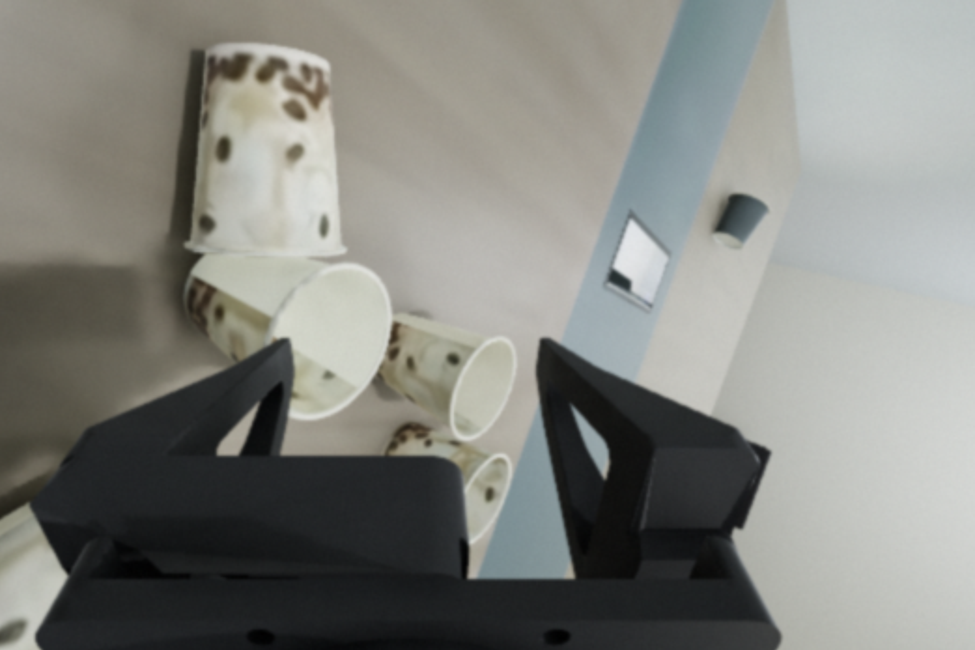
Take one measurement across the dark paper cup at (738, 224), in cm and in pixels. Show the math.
Actual size ~ 10.7 cm
Endpoints: (728, 246), (753, 196)
Apparent size = sqrt((753 - 728)**2 + (246 - 196)**2) = 56 px
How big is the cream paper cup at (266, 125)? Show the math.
Actual size ~ 9.1 cm
Endpoints: (266, 45), (266, 257)
Apparent size = 257 - 45 = 212 px
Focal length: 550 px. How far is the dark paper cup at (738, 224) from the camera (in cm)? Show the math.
Distance from the camera = focal length * actual size / apparent size = 550 * 10.7 / 56 = 105.1 cm
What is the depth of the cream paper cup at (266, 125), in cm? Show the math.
Distance from the camera = focal length * actual size / apparent size = 550 * 9.1 / 212 = 23.6 cm
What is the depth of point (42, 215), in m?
0.236
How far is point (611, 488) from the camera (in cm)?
11.6
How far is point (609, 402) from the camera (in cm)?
11.6
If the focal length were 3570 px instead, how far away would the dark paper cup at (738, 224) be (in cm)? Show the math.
Distance from the camera = focal length * actual size / apparent size = 3570 * 10.7 / 56 = 682.1 cm
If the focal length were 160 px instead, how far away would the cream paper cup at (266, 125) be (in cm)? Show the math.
Distance from the camera = focal length * actual size / apparent size = 160 * 9.1 / 212 = 6.9 cm
